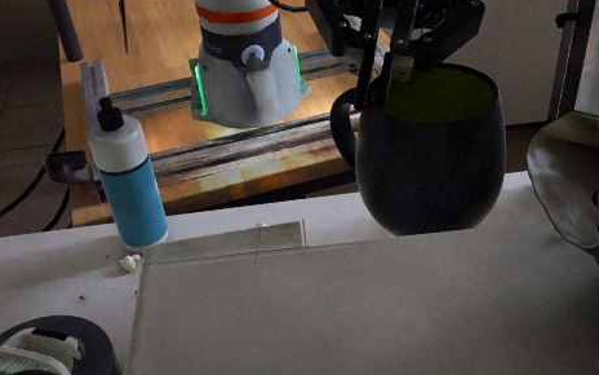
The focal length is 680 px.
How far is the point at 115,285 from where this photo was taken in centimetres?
83.4

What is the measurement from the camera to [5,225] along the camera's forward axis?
7.086 feet

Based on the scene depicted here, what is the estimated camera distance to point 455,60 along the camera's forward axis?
2090mm

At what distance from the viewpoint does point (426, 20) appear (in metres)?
0.484

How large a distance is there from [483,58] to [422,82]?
170.1 centimetres

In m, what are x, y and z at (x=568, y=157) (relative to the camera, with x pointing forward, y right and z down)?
(0.345, 0.138, -0.016)

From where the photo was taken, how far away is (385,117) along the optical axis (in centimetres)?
42.9

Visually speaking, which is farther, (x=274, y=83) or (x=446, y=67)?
(x=274, y=83)

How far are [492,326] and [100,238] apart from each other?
26.38 inches

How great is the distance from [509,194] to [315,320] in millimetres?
619

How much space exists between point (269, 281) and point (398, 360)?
0.089 metres

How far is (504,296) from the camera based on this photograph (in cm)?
36.0

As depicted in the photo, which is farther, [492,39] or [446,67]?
[492,39]

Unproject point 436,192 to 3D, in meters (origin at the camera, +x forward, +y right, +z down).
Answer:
(0.434, 0.088, 0.003)

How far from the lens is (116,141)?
76.7 centimetres

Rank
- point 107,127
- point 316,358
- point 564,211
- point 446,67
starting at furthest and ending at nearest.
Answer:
point 107,127
point 446,67
point 316,358
point 564,211

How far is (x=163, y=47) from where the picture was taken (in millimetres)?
1347

